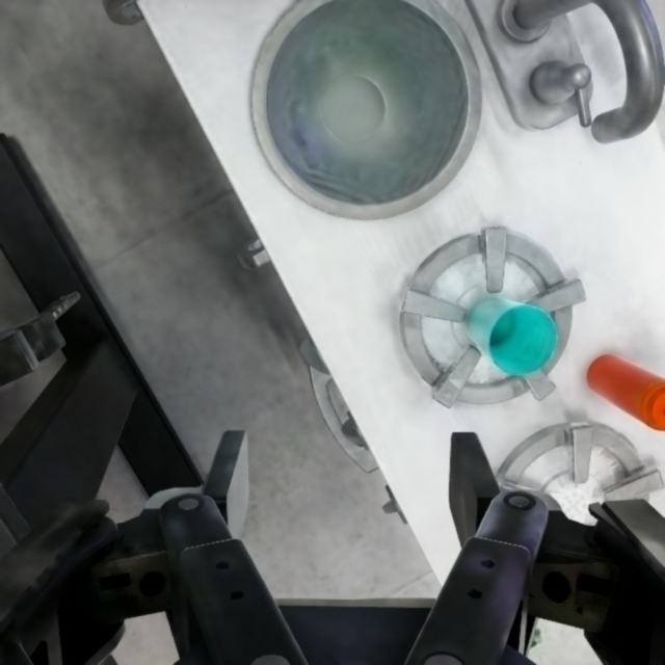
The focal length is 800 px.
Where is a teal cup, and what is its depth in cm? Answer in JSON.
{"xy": [510, 329], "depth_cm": 59.7}
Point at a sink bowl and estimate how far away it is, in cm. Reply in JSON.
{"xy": [364, 67], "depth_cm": 61.5}
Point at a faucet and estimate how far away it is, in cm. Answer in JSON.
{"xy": [641, 60], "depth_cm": 41.9}
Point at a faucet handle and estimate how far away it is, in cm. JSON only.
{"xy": [575, 79], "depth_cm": 51.3}
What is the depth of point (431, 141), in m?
0.607
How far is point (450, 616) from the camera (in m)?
0.125
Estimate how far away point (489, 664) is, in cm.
11.6
